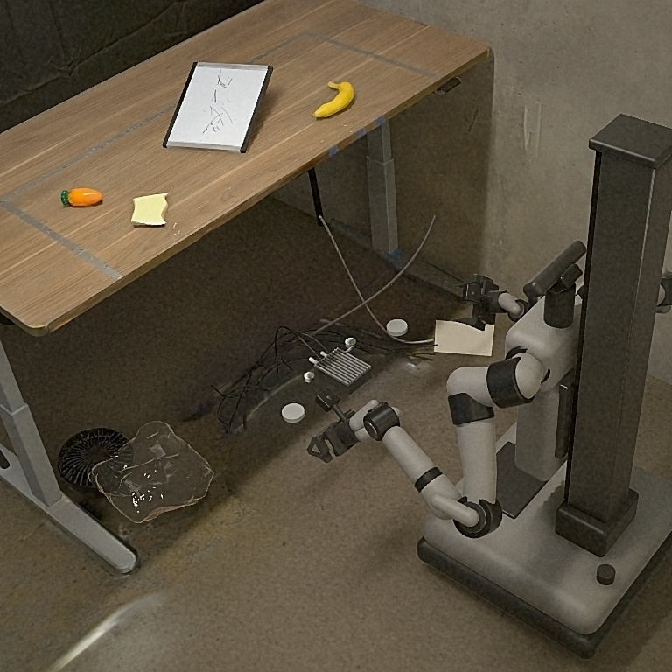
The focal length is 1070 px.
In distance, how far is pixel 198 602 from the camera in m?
2.636

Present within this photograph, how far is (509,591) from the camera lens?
243.7cm

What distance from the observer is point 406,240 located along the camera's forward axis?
355.9 cm

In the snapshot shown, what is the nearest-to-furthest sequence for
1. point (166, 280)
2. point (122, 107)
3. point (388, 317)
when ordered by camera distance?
point (122, 107) < point (388, 317) < point (166, 280)

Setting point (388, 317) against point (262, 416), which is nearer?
point (262, 416)

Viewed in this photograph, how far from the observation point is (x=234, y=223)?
385.7cm

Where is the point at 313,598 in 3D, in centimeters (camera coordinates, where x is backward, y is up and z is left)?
(-261.6, -64.4, 5.5)

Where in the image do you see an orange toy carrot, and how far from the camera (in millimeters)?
[78,199], 2410 millimeters

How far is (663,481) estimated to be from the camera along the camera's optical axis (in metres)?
2.562

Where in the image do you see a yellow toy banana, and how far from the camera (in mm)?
(348, 90), 2673 mm

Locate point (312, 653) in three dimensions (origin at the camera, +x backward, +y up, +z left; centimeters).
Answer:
(-250.3, -74.3, 5.4)

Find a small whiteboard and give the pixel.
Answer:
[211,122]

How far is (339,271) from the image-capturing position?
3.594 metres

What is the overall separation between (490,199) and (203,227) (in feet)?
3.774

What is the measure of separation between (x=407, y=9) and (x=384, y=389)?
1093 millimetres

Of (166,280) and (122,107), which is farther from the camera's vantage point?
(166,280)

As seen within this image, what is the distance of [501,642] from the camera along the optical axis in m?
2.484

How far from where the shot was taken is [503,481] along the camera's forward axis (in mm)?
2590

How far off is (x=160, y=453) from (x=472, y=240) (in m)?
1.182

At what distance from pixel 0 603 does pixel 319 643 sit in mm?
822
